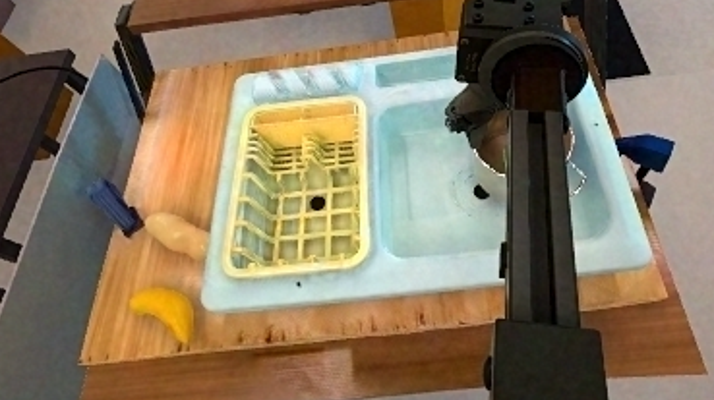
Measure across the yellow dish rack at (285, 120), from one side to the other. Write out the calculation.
True size ~ 13.3 cm
Opposite edges: (232, 189), (369, 185)
Apparent size = sqrt((369 - 232)**2 + (189 - 185)**2) = 137 px
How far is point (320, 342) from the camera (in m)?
0.460
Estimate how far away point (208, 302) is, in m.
0.398
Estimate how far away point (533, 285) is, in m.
0.143
